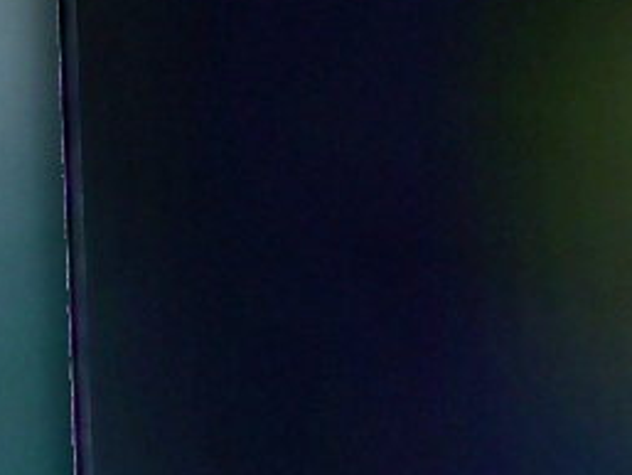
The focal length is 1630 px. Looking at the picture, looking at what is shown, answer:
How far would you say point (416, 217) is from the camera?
18.6 cm

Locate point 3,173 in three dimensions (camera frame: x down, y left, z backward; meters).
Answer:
(-0.008, 0.037, -0.197)

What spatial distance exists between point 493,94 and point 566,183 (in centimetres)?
1.3

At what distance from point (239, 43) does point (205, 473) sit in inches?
1.97

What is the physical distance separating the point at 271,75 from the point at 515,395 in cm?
4.6

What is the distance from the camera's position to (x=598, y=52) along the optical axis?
0.604 ft

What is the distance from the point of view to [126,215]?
187mm

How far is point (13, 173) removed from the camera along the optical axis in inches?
7.74

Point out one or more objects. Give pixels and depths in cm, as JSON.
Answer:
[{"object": "black phone", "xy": [466, 385], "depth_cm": 18.8}]

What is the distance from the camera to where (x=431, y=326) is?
0.188 metres

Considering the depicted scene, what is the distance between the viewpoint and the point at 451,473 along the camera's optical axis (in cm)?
18.9

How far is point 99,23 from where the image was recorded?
185 millimetres

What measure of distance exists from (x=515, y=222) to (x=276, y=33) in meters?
0.035

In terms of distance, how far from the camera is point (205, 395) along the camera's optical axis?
189 mm

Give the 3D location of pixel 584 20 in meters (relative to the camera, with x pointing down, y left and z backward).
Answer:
(-0.024, -0.030, -0.184)
